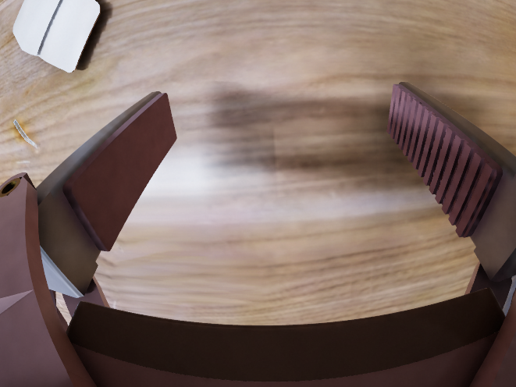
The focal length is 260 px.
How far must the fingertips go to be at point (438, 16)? About 105 millimeters from point (438, 16).
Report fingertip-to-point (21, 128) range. 183 millimeters, roughly.
